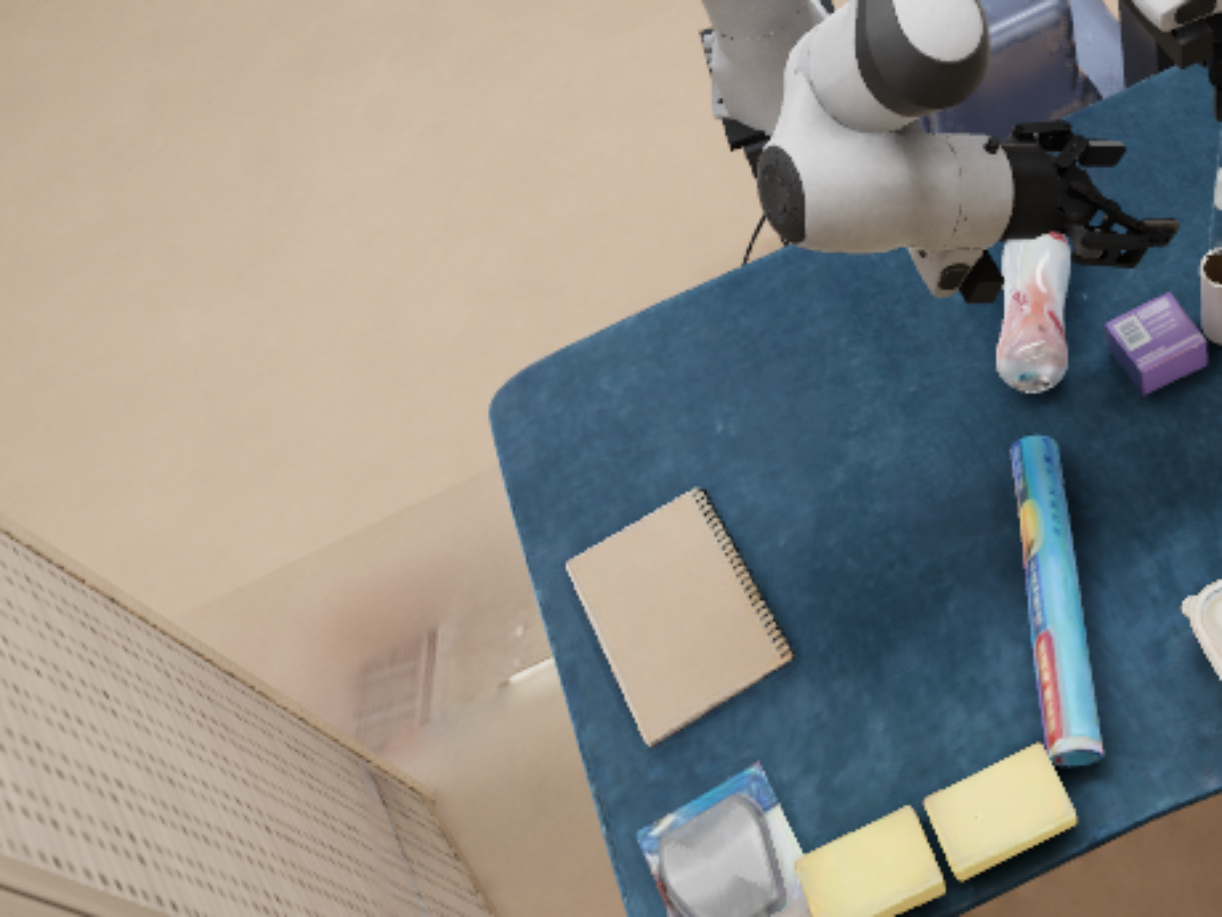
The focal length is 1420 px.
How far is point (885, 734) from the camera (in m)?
1.233
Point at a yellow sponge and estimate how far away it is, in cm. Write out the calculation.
Location: (840, 902)
Edge pixels: (808, 901), (929, 848)
Size in pixels = sqrt((929 - 808)**2 + (901 - 848)**2) = 132 px
Real size ~ 10.6 cm
Depth = focal length * real size / size in pixels = 1420 * 10.6 / 132 = 114.0 cm
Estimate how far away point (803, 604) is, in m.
1.321
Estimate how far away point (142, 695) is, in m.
1.377
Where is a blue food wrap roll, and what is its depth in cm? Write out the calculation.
Location: (1045, 493)
Edge pixels: (1029, 436), (1076, 765)
Size in pixels = sqrt((1076 - 1029)**2 + (765 - 436)**2) = 332 px
Real size ~ 29.4 cm
Depth = focal length * real size / size in pixels = 1420 * 29.4 / 332 = 125.7 cm
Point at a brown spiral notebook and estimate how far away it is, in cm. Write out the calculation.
Location: (697, 586)
Edge pixels: (606, 655), (752, 574)
Size in pixels = sqrt((752 - 606)**2 + (655 - 574)**2) = 167 px
Real size ~ 15.6 cm
Depth = focal length * real size / size in pixels = 1420 * 15.6 / 167 = 132.6 cm
